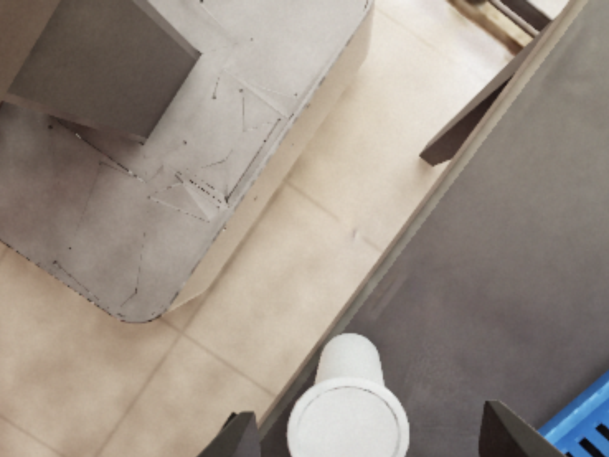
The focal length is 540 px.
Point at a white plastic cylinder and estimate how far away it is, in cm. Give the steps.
Location: (352, 449)
Endpoints: (305, 392), (407, 445)
Size in pixels = √((407 - 305)² + (445 - 392)²) = 115 px
Real size ≈ 2.9 cm
Distance from the camera = focal length × real size / size in pixels = 540 × 2.9 / 115 = 13.6 cm
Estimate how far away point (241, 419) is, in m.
0.106
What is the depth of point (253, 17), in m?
0.584
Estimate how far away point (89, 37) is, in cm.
40.1
